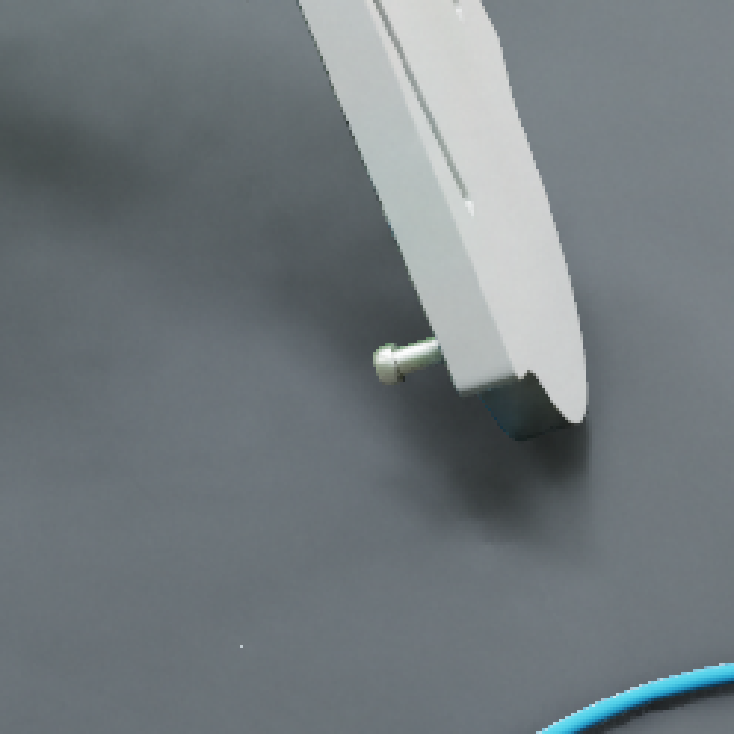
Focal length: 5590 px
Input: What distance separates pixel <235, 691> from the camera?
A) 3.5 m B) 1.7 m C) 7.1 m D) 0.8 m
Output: B)
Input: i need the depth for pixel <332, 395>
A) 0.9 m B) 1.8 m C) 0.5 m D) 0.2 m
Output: B)
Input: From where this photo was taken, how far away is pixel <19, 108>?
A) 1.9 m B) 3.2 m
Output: A)
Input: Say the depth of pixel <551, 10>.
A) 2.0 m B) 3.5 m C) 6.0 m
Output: A)
